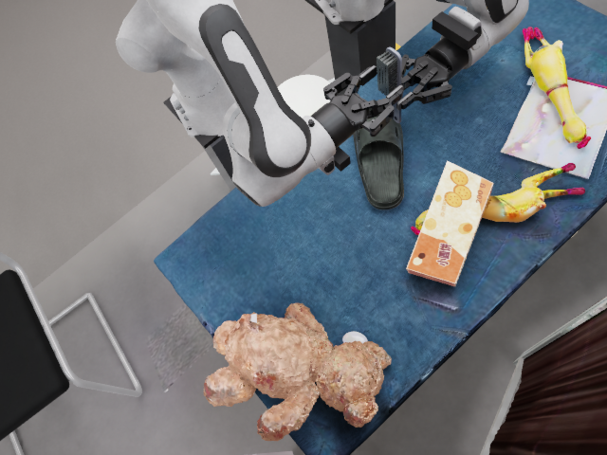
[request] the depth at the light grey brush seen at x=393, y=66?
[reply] 87.5 centimetres.
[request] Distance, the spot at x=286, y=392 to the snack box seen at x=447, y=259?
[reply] 39.9 centimetres.
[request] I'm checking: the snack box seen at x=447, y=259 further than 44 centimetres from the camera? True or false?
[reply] True.
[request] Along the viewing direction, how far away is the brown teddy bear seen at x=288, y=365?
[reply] 86.4 centimetres.
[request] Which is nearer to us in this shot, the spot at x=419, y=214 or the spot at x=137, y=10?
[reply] The spot at x=137, y=10.
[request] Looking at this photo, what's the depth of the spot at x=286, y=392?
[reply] 88.6 centimetres.
